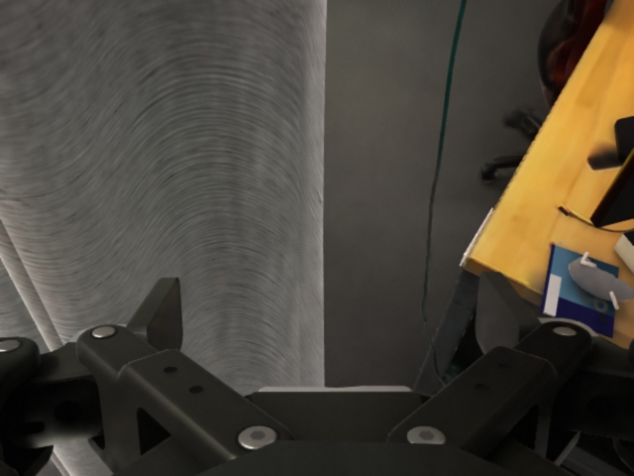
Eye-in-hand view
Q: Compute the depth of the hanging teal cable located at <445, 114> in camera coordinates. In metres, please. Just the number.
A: 0.819
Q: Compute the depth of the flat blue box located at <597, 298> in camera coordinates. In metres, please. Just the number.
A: 1.274
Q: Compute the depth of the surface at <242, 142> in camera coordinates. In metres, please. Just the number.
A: 0.336
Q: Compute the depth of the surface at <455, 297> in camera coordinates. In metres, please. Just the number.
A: 1.442
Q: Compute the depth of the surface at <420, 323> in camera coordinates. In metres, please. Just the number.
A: 2.131
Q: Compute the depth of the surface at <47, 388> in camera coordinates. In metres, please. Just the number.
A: 0.133
